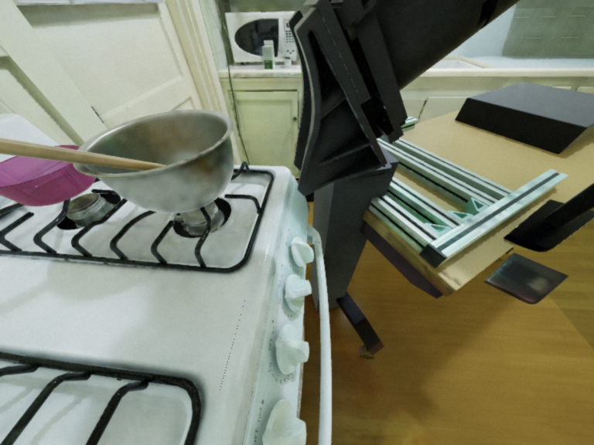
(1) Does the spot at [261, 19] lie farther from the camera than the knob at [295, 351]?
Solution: Yep
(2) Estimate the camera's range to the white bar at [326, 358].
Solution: ~306 mm
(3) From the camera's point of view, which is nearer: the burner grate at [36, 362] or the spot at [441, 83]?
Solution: The burner grate at [36, 362]
